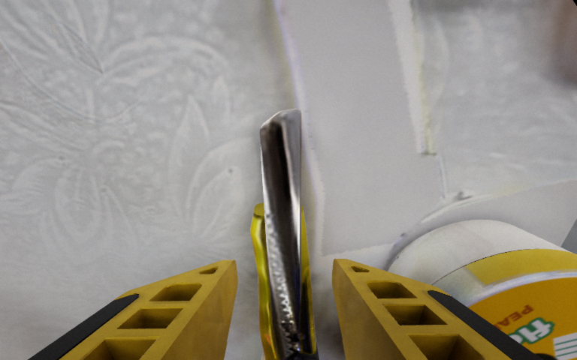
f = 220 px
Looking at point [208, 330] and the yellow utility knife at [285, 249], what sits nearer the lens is point [208, 330].
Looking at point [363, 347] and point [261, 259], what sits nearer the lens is point [363, 347].
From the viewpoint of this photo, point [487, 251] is 83 millimeters away.
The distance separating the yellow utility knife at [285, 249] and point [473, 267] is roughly 69 millimeters.
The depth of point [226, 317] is 80 millimeters.
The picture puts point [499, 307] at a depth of 73 millimeters.
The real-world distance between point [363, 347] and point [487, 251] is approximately 62 millimeters.
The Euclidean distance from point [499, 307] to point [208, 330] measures 94 millimeters.
